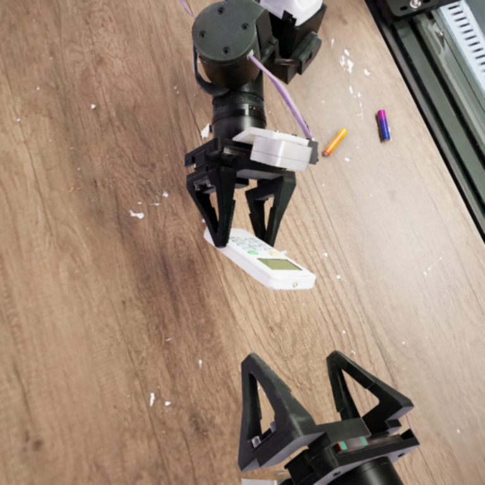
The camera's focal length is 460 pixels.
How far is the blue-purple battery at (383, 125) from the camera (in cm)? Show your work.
Actual size ≈ 4.5 cm
Edges: (380, 110), (386, 141)
Size in pixels = √((386 − 380)² + (141 − 110)²) = 32 px
Distance from the camera = focal length × actual size / size in pixels = 460 × 4.5 / 32 = 64.7 cm
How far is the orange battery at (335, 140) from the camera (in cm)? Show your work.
Actual size ≈ 4.5 cm
Edges: (325, 154), (345, 129)
Size in pixels = √((345 − 325)² + (154 − 129)²) = 32 px
Distance from the camera = focal length × actual size / size in pixels = 460 × 4.5 / 32 = 64.7 cm
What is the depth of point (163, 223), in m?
0.609
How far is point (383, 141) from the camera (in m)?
0.629
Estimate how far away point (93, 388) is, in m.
0.561
